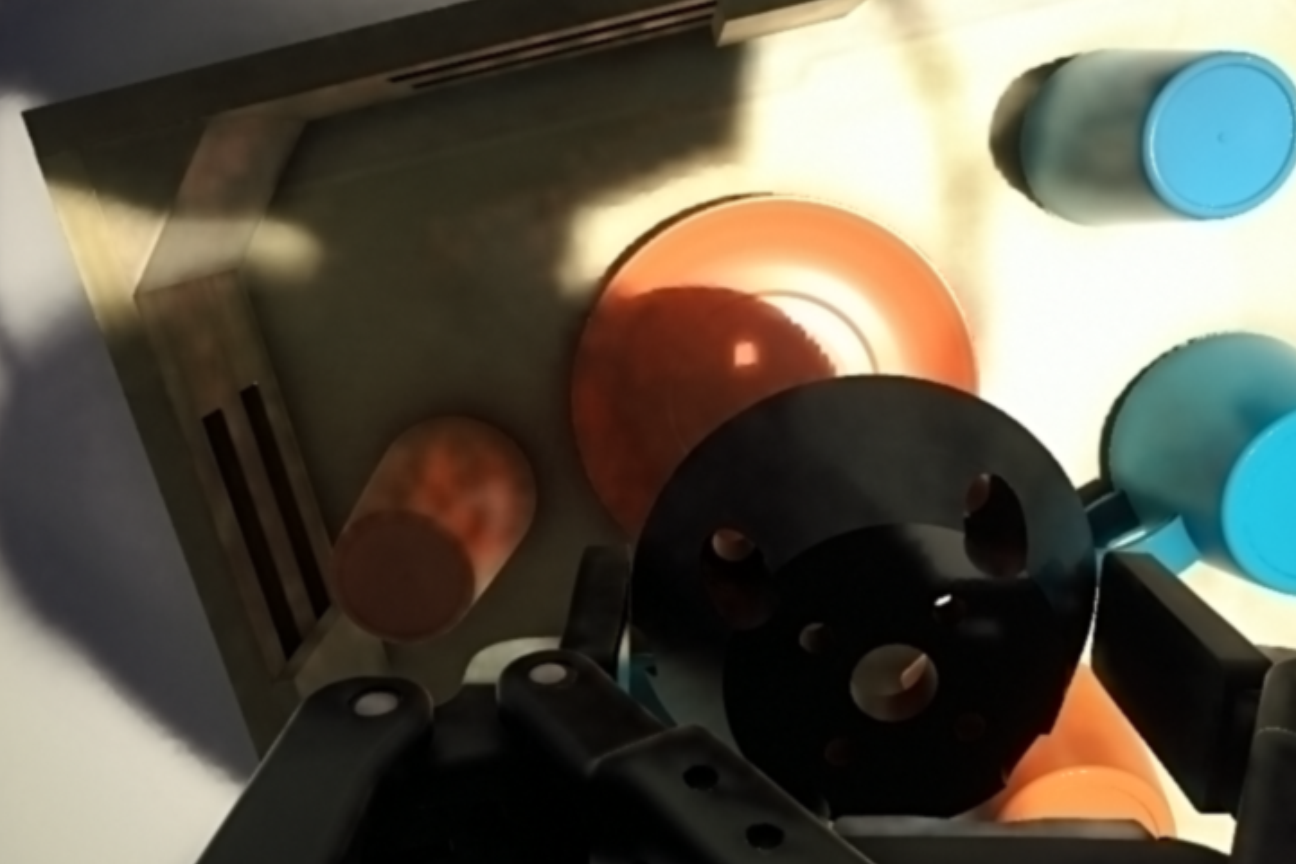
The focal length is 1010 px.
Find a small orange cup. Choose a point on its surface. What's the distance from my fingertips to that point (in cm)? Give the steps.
Where the fingertips would meet: at (855, 576), depth ≈ 17.0 cm
Small orange cup: at (439, 525), depth ≈ 20.4 cm
Ahead = object depth − fingertip depth = 20.4 − 17.0 = 3.4 cm
Right of the fingertips ≈ -7.8 cm
Down from the fingertips ≈ -0.4 cm
Distance = √(ahead² + right² + down²) = √(3.4² + (-7.8)² + (-0.4)²) = 8.5 cm
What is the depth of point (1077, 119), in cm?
21.0
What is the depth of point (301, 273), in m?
0.247
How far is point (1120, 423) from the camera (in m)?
0.252
